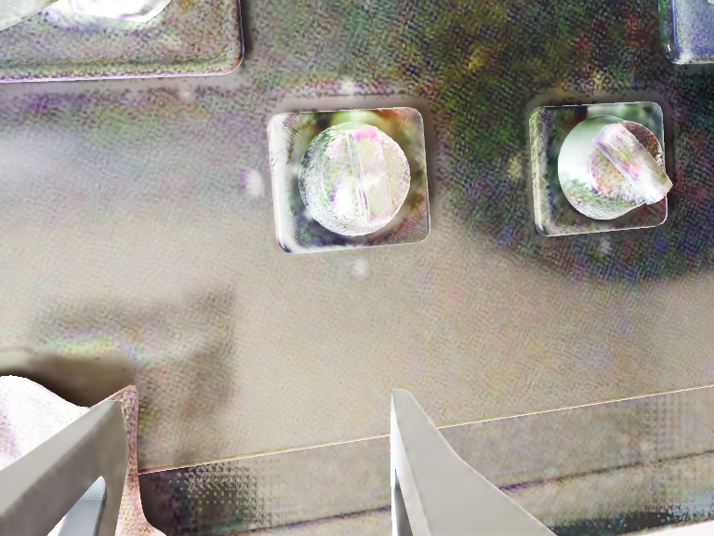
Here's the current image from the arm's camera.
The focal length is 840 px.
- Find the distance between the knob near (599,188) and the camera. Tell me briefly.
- Around 11.4 inches.
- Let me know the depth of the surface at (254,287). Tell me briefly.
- Estimated at 10.9 inches.
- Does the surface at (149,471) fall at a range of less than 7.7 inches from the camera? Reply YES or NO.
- NO.
